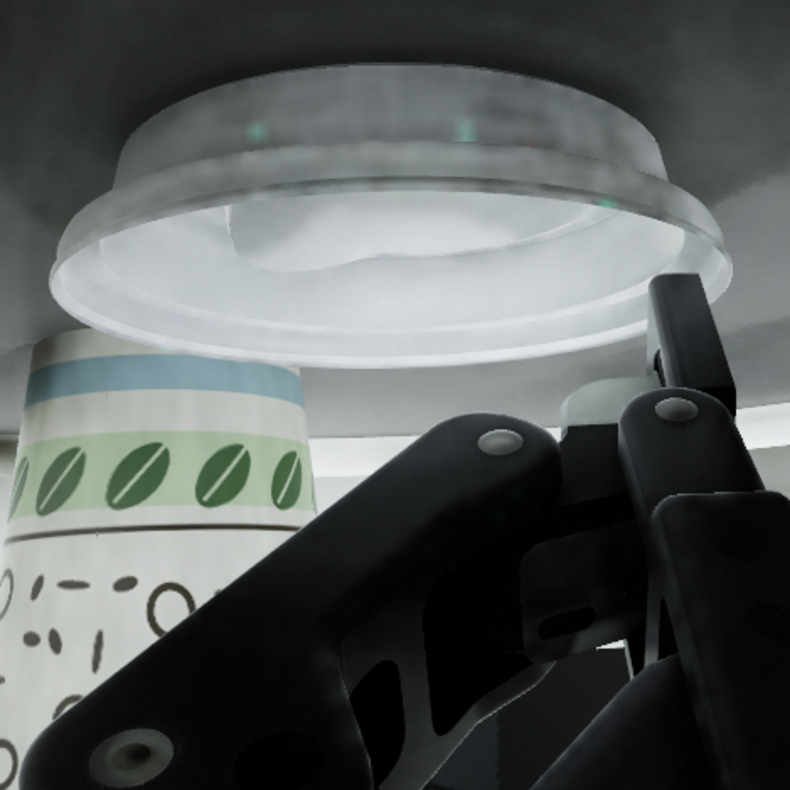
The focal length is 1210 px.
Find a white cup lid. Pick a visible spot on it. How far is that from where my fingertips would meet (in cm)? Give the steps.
Where the fingertips would meet: at (753, 339), depth ≈ 17.0 cm
White cup lid: at (459, 201), depth ≈ 17.9 cm
Forward = object depth − fingertip depth = 17.9 − 17.0 = 0.9 cm
Right of the fingertips ≈ -4.2 cm
Down from the fingertips ≈ -2.1 cm
Straight-line distance = √(forward² + right² + down²) = √(0.9² + (-4.2)² + (-2.1)²) = 4.8 cm
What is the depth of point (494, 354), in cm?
21.4
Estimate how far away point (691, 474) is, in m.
0.113
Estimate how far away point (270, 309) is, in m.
0.203
